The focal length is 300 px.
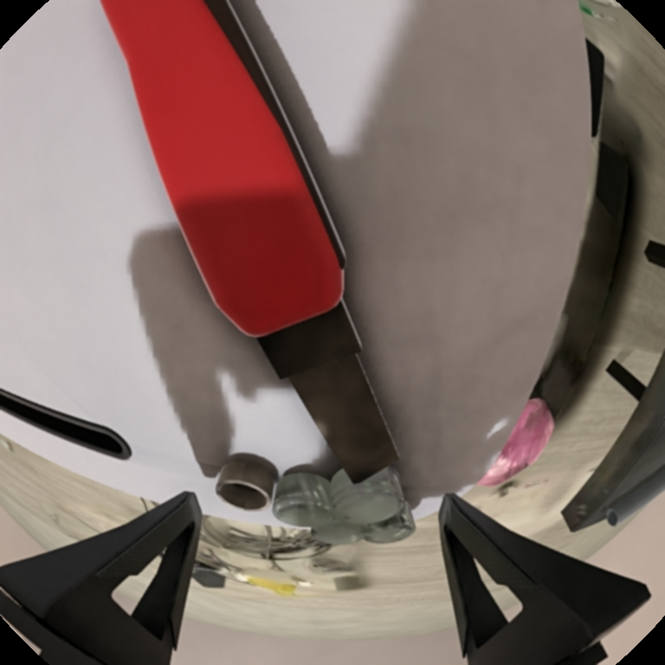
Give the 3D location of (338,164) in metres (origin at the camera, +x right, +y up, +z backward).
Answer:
(0.001, 0.038, -0.061)

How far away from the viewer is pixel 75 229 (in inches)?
2.52

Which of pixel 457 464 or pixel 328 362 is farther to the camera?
pixel 457 464

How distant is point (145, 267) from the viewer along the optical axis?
0.070 meters

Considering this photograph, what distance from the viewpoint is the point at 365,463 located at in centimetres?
8.8

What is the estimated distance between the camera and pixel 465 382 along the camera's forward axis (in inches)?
3.38

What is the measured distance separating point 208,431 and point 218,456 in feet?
0.044

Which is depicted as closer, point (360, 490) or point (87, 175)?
point (87, 175)

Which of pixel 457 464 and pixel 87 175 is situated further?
pixel 457 464

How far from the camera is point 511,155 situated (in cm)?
5.7

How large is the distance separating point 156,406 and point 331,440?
0.063 meters

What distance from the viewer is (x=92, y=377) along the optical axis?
0.286 ft

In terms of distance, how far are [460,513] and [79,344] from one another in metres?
0.142

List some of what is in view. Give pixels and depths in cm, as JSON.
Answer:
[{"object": "grey pipe", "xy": [615, 519], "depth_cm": 16.5}]

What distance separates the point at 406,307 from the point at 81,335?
107 mm

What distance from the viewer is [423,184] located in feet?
0.204

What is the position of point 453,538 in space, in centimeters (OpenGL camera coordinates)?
(4.3, -7.3, -8.4)

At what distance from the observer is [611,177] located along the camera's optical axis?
253 mm
